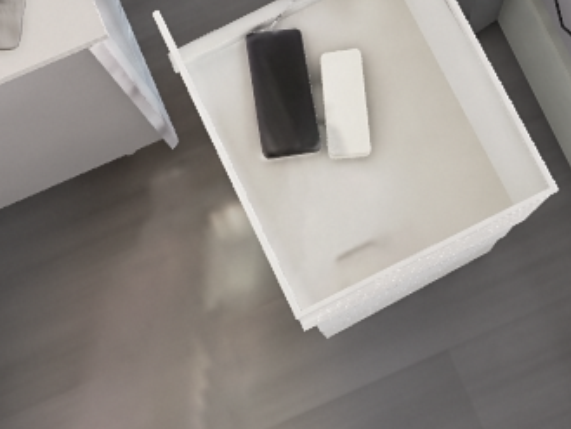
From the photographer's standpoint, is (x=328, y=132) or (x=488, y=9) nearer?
(x=328, y=132)

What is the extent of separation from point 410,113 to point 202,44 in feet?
0.981

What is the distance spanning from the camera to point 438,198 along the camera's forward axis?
150.1cm

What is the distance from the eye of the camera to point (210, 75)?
1549 mm

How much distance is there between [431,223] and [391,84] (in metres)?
0.196

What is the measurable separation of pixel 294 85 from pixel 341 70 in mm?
67

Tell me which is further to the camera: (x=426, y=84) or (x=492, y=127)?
(x=426, y=84)

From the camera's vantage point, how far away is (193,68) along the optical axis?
5.093 feet

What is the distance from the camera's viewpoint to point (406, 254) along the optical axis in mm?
1492

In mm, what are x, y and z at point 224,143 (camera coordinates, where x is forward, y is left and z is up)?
(1533, 82, 96)

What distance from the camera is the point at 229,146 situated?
153.2cm

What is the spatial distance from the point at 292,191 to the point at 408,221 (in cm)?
15.9

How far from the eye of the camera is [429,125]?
151.7cm

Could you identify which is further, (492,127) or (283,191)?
(283,191)

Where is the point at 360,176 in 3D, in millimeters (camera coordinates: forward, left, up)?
(1513, -99, 51)

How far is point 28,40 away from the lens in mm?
1324

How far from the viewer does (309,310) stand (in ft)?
4.178

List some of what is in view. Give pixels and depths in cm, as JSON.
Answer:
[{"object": "white open-topped container", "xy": [403, 193], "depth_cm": 150.5}, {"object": "white power bank", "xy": [341, 96], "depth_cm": 150.6}, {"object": "black phone", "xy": [285, 59], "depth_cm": 153.4}]
